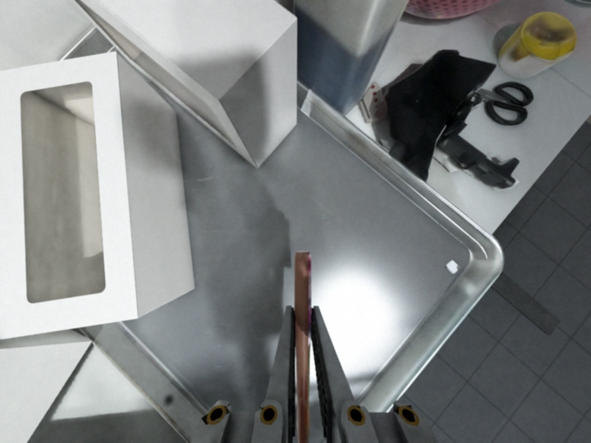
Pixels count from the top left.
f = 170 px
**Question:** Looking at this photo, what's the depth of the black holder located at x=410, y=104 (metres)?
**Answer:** Approx. 0.214 m

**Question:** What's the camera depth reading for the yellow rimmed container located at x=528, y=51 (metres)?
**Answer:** Approx. 0.225 m

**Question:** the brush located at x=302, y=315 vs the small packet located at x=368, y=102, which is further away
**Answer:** The small packet

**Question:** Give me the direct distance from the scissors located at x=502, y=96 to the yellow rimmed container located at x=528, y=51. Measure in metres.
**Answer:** Approx. 0.050 m

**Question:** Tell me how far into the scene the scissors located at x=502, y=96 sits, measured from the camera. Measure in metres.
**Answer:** Approx. 0.247 m

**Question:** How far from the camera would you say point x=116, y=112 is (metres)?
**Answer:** Approx. 0.161 m

